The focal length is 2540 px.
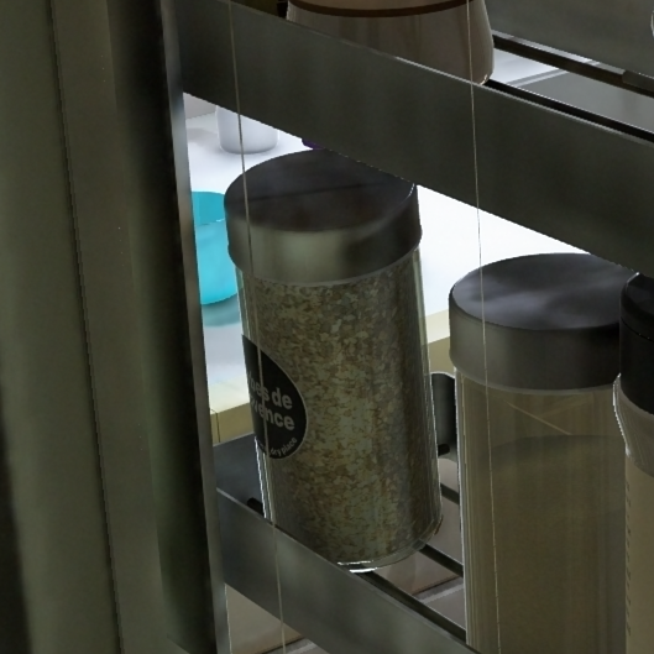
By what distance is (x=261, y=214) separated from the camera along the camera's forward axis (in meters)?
0.57

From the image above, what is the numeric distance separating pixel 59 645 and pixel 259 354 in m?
0.14

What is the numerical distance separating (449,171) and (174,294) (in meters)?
0.12

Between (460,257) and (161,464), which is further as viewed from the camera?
(460,257)

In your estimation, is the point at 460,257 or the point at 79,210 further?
the point at 460,257

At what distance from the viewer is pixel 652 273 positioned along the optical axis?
1.474 ft

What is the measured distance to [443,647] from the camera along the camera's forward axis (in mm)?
543

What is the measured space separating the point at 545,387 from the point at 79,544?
18.8 cm

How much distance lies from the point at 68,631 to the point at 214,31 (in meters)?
0.19

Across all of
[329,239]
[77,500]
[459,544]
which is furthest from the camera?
[459,544]

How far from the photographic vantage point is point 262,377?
584 millimetres

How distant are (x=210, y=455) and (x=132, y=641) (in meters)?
0.07

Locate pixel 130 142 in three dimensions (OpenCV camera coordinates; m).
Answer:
(-0.046, -0.043, 0.590)

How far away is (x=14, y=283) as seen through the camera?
64.0 centimetres

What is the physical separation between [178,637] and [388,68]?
19.4 cm

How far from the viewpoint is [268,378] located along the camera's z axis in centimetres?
58.3

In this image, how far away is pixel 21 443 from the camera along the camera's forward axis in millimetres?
662

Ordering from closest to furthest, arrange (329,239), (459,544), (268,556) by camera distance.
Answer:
(329,239)
(268,556)
(459,544)

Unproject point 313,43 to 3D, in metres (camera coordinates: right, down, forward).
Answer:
(-0.003, -0.058, 0.522)

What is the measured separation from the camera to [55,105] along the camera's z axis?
0.59 m

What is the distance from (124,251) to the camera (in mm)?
615

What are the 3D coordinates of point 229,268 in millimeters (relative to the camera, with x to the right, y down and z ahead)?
(-83, -50, 2169)

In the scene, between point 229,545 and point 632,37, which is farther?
point 229,545
